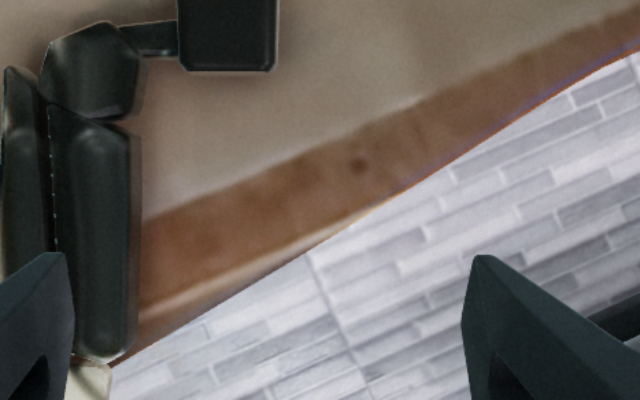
Please tell me the depth of point (63, 111) as seen from the camera. In millimeters, please. Number only.
170

Point (473, 359) — depth, in millimeters? Number only.
116

Quick one: depth of point (614, 385), in millimeters? Number only.
76

